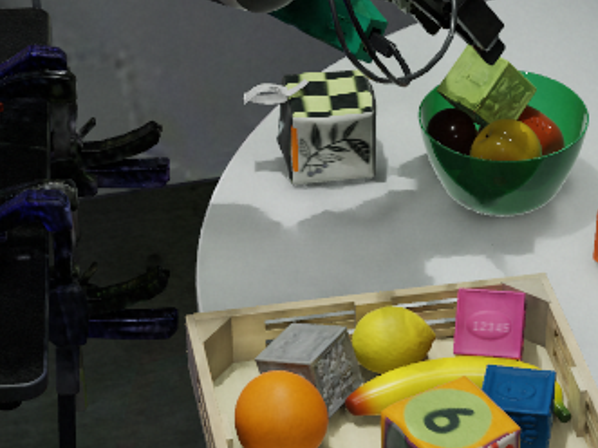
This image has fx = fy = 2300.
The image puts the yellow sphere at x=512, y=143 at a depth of 199 centimetres.
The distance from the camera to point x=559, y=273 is 198 centimetres.
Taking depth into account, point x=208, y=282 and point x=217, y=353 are 14 centimetres apart.
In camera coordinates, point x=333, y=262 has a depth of 200 centimetres.
